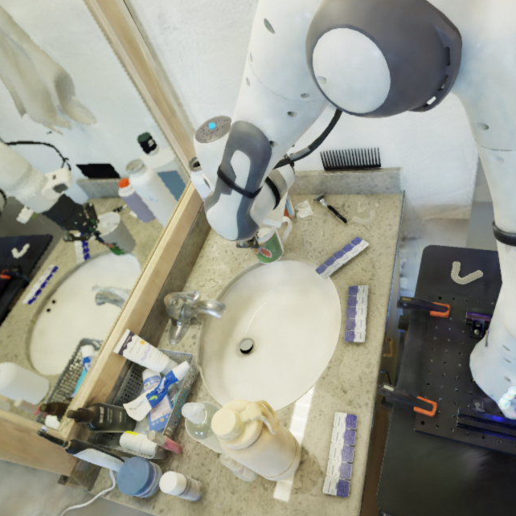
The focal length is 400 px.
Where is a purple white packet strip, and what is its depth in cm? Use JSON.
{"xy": [345, 472], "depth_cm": 72.9}
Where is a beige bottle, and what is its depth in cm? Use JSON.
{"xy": [286, 450], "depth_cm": 68.4}
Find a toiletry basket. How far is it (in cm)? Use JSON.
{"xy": [193, 374], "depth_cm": 90.5}
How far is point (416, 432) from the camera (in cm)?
74.4
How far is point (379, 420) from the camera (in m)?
1.128
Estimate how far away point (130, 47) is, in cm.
86.0
